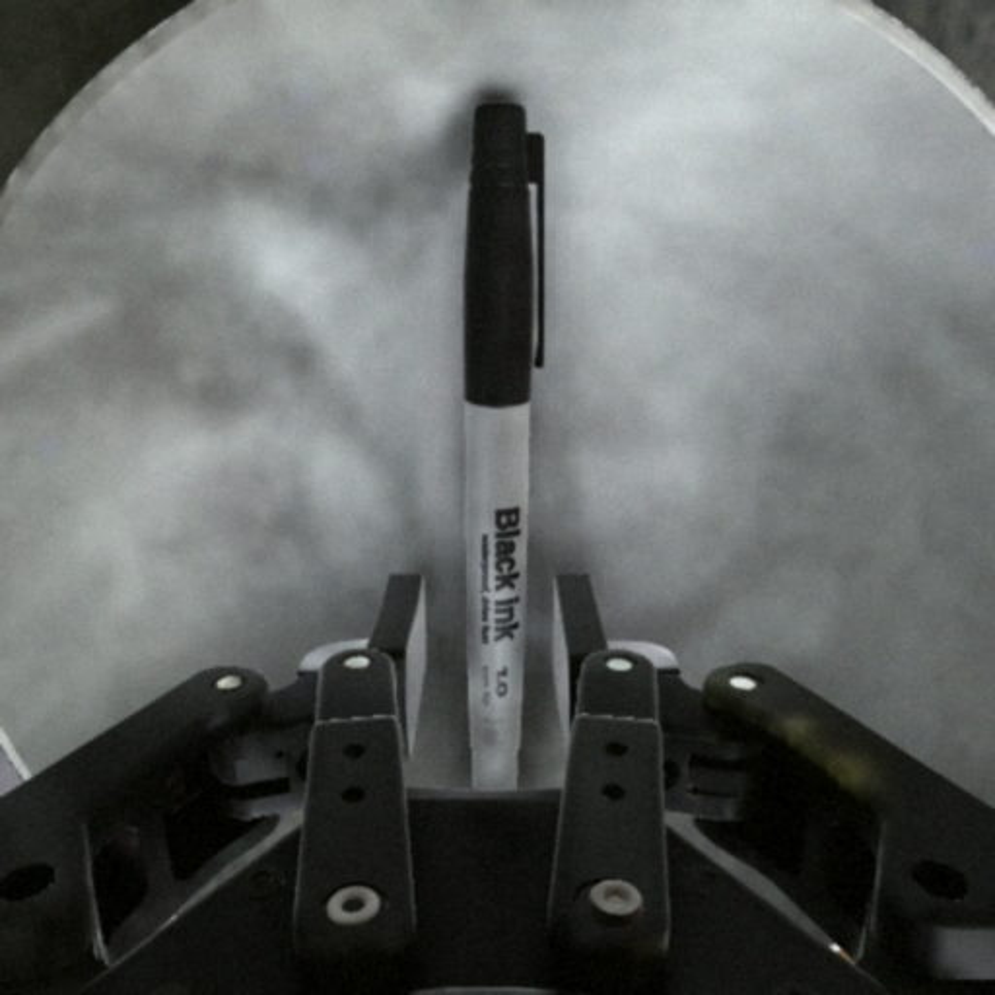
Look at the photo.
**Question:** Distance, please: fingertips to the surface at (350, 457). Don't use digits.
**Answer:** Forty-five millimetres

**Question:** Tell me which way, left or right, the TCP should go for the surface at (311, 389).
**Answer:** Left

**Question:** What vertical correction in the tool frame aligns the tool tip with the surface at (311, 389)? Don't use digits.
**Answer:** Up by forty-six millimetres

